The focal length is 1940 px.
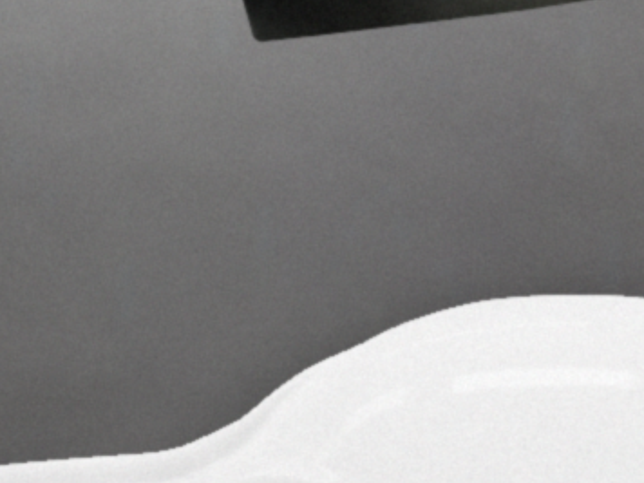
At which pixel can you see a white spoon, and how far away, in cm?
[411,451], 15.4 cm

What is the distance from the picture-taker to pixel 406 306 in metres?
0.186

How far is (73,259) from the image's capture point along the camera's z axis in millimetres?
205

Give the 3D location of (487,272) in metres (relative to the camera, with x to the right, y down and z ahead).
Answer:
(0.016, 0.003, 0.188)

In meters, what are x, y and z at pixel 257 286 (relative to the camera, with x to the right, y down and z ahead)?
(-0.006, 0.005, 0.194)

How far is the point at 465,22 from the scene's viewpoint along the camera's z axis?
230mm

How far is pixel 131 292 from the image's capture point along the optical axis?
0.649ft

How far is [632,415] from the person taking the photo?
0.498ft

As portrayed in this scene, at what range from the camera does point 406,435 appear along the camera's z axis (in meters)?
0.154

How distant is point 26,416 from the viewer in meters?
0.184

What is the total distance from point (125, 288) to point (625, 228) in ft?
0.167

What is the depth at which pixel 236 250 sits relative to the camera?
200 millimetres
